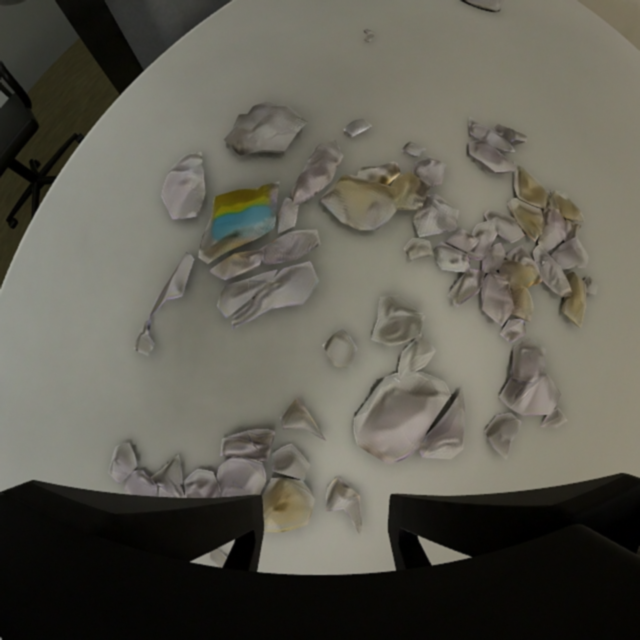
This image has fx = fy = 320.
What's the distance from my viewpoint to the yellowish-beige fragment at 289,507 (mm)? 153 mm
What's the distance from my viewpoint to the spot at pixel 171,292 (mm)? 174 mm
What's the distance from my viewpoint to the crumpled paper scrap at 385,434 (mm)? 158 mm
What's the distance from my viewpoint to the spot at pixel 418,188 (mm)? 173 mm
